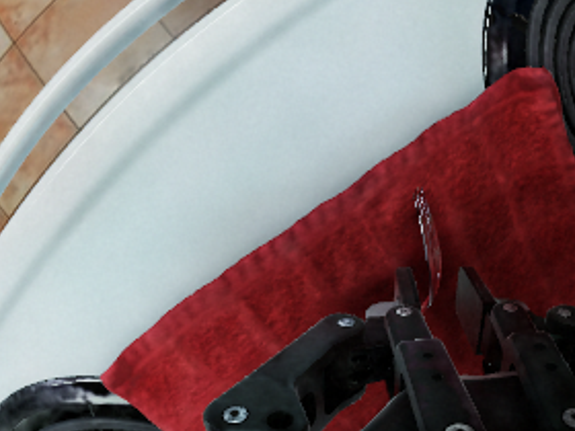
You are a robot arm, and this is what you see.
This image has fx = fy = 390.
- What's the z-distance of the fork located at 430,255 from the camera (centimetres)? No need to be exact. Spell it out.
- sixteen centimetres
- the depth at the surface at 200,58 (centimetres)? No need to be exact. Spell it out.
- fifteen centimetres
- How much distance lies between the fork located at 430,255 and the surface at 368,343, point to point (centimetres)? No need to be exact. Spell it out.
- six centimetres
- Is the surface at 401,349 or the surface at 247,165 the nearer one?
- the surface at 401,349
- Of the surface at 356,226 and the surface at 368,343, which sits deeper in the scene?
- the surface at 356,226
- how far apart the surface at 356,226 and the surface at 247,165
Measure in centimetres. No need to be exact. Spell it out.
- five centimetres
